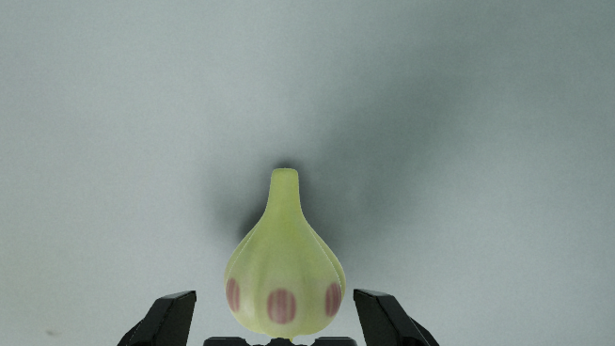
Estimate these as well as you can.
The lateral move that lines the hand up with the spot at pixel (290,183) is 0.008 m to the right.
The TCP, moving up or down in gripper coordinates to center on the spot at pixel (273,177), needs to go 0.054 m up.
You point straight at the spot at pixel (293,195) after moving 0.010 m to the right and 0.046 m up.
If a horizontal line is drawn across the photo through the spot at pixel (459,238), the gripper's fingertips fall below it.
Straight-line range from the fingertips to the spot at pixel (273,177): 0.055 m.
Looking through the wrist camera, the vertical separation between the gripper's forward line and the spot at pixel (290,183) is 0.052 m up.
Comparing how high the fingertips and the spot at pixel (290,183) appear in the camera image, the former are lower.
